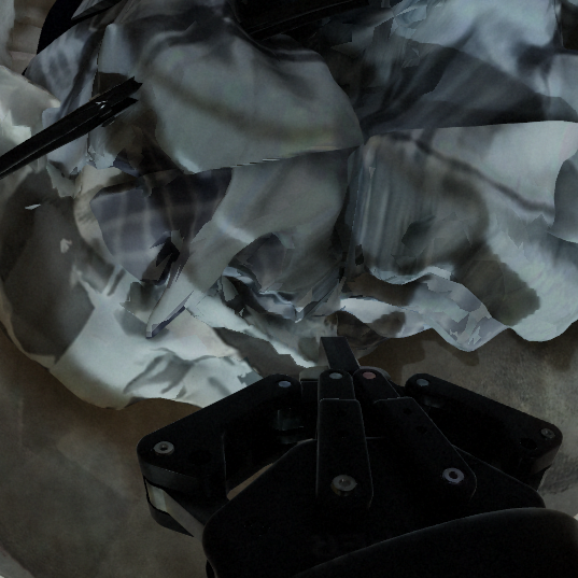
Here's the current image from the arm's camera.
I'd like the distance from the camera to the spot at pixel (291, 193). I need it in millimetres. The depth is 113 mm.
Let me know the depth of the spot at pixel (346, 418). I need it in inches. Roughly 3.6 in.
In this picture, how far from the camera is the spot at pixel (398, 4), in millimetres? I'd say 82 mm.
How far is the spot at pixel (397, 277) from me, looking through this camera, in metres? Estimated at 0.117 m.
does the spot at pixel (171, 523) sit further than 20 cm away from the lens No.
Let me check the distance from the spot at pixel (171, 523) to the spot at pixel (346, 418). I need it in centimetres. 5.5 cm
